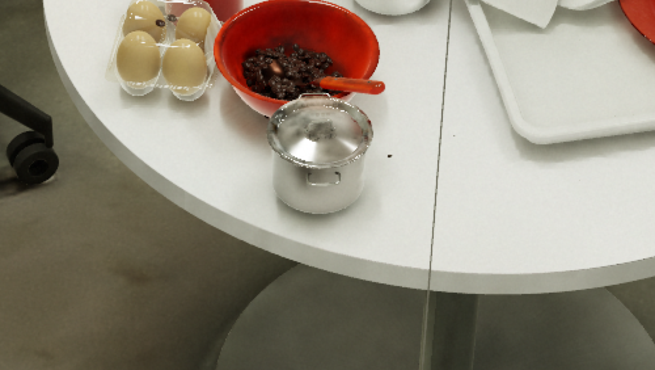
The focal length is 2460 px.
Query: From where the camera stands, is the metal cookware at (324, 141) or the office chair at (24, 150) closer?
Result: The metal cookware.
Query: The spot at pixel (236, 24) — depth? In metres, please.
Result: ~2.46 m.
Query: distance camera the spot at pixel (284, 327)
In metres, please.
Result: ~3.19 m.
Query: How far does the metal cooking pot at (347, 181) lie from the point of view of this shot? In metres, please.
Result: ~2.32 m.
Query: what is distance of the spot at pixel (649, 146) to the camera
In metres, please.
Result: ~2.42 m.
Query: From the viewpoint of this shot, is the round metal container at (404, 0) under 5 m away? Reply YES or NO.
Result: YES.
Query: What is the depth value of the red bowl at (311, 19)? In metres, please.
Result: ~2.49 m.
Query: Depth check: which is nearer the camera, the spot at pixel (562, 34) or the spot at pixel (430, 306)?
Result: The spot at pixel (562, 34).
